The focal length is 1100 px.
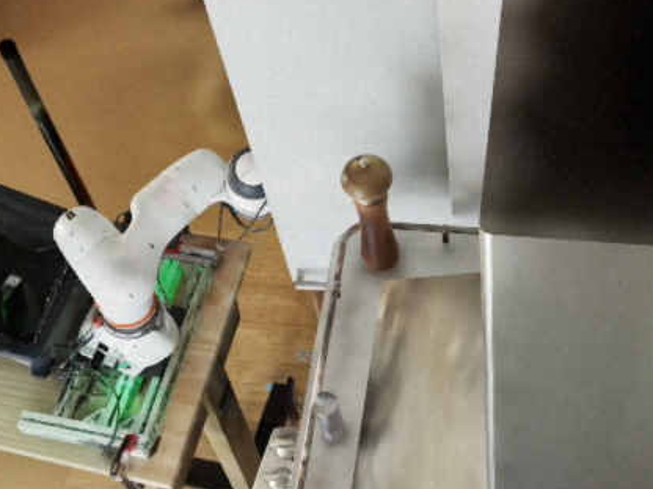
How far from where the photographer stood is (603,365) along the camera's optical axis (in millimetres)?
675

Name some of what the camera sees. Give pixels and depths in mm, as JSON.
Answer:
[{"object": "metal shaker", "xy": [333, 431], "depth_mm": 1363}, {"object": "wooden pepper mill", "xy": [377, 177], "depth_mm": 1344}]

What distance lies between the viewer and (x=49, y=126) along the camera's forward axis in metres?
2.25

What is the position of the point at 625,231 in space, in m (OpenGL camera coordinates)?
(0.151, 0.007, -0.561)

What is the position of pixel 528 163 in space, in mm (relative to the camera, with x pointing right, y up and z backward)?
(107, 43, -591)

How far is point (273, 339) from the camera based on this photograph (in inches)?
134.64

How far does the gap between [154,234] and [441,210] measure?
2.202 feet

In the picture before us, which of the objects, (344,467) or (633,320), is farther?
(344,467)

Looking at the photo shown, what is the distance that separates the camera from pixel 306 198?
1.66m

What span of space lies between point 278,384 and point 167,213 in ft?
4.05

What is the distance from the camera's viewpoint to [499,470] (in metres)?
0.85

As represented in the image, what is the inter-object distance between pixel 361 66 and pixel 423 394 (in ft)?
1.39

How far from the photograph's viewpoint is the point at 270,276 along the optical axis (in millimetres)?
3541

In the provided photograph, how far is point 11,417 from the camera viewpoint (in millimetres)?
2387

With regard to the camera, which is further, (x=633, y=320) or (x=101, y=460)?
(x=101, y=460)

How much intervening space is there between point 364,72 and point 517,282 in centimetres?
82.7

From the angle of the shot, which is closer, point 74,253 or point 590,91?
point 590,91

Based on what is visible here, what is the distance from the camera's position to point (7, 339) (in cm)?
228.8
